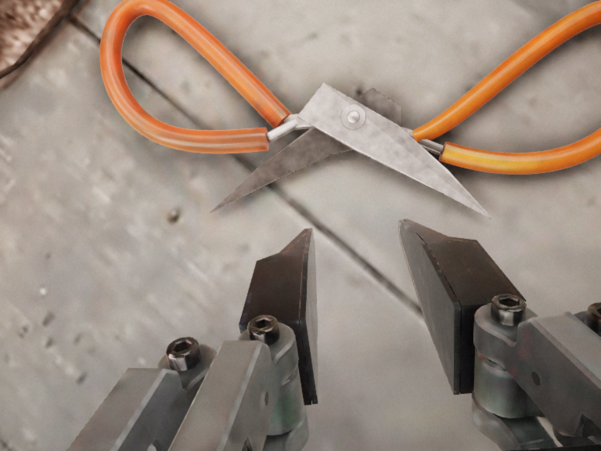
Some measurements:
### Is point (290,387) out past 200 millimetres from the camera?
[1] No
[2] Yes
[1]

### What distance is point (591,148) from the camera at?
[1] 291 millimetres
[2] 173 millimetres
[2]

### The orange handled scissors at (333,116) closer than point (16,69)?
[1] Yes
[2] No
[1]

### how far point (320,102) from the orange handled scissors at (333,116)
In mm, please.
8 millimetres

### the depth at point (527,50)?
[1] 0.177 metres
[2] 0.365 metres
[1]

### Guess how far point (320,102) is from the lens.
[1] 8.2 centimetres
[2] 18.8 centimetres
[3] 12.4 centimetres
[2]

